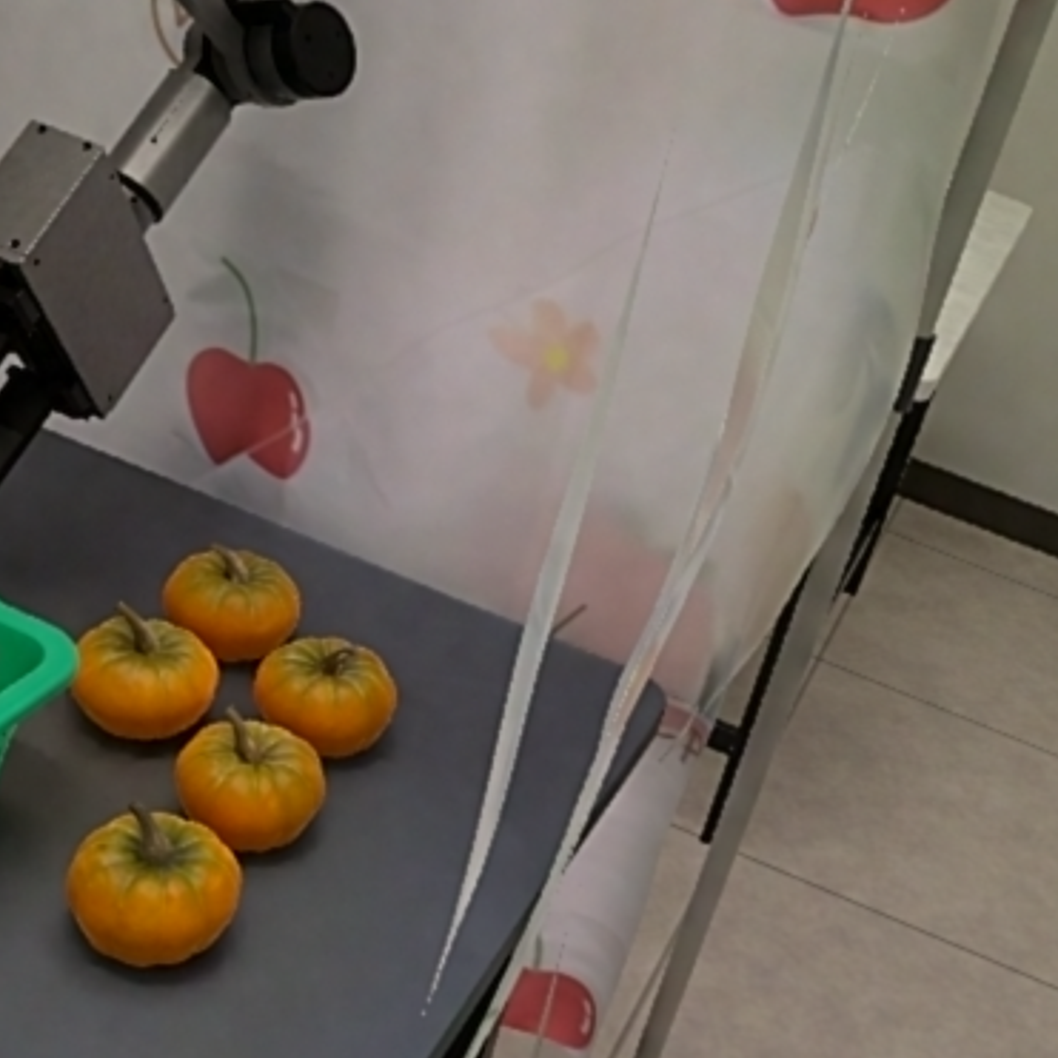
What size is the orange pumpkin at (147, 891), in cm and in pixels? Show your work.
Real size ≈ 7.6 cm
Endpoints: (94, 945), (209, 830)
Size in pixels = √((209 - 94)² + (945 - 830)²) = 163 px
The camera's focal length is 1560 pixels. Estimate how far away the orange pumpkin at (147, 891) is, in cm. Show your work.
Distance from the camera = focal length × real size / size in pixels = 1560 × 7.6 / 163 = 72.7 cm
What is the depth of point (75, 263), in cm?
82.4
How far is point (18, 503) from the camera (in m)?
1.06
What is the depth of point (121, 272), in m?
0.87
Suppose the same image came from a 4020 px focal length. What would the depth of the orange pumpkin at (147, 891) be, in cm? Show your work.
Distance from the camera = focal length × real size / size in pixels = 4020 × 7.6 / 163 = 187.4 cm
